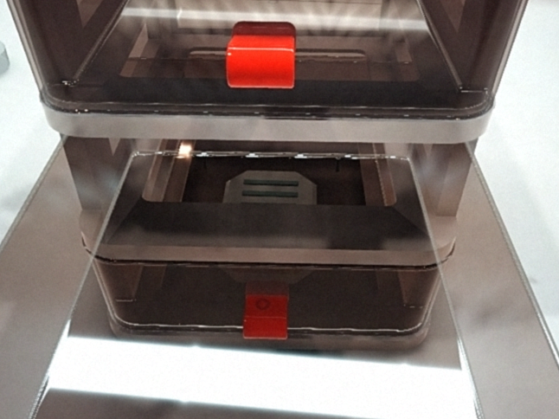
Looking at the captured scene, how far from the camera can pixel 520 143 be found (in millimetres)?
335

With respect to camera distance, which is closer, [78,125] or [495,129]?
[78,125]

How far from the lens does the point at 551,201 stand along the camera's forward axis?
295mm

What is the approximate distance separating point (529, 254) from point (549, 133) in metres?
0.11

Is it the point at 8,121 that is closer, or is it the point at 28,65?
the point at 8,121

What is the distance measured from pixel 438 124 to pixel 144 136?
0.268 ft

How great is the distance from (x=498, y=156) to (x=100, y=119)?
0.806 ft

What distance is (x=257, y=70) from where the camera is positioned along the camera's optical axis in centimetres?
12.5

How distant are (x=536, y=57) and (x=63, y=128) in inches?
14.85

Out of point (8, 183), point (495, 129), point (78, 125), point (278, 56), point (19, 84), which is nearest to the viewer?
point (278, 56)

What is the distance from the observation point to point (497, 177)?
0.31 m

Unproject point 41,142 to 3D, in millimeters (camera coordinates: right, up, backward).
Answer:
(-142, 40, -333)

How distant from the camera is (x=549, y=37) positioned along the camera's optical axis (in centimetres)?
44.8

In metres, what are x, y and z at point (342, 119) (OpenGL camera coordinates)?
(0.017, 0.025, -0.154)

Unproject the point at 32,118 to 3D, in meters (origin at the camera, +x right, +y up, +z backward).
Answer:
(-0.156, 0.058, -0.353)

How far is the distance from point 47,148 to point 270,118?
8.67 inches

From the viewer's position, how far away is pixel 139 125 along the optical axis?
155mm

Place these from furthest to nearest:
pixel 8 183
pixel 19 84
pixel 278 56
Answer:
1. pixel 19 84
2. pixel 8 183
3. pixel 278 56

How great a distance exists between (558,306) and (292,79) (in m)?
0.18

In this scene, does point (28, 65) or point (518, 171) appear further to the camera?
point (28, 65)

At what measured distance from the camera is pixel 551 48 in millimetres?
432

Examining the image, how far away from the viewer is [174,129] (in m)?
0.16

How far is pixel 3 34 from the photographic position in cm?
44.6
